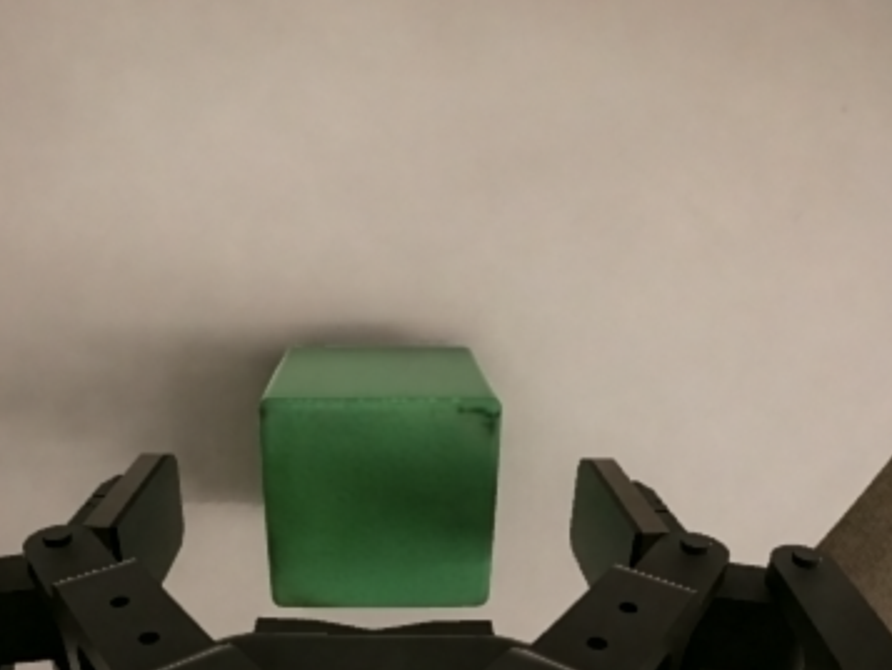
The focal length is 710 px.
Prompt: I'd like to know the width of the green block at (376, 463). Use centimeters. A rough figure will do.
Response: About 5 cm, judging by the image.

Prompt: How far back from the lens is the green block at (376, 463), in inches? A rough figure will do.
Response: 5 in, roughly.

